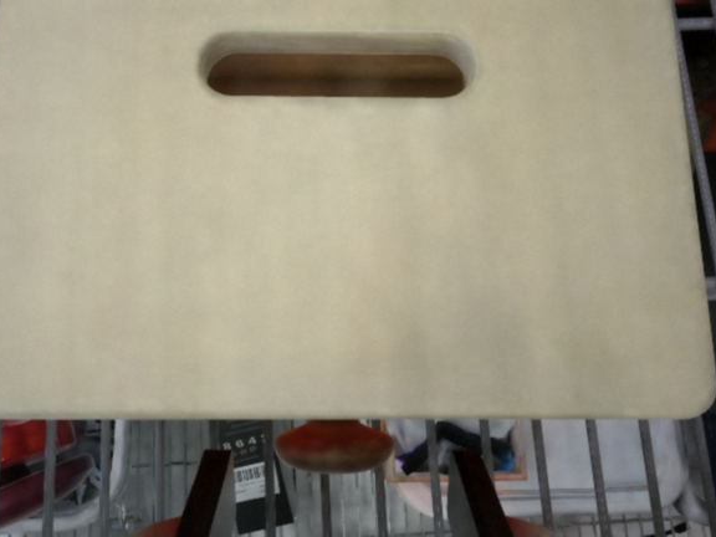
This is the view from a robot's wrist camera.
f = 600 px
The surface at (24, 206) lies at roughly 12.0 cm from the camera.
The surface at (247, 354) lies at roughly 11.7 cm from the camera.
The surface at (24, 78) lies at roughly 12.6 cm from the camera.
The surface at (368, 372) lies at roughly 11.8 cm from the camera.
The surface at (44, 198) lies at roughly 12.1 cm from the camera.
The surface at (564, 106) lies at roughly 13.2 cm from the camera.
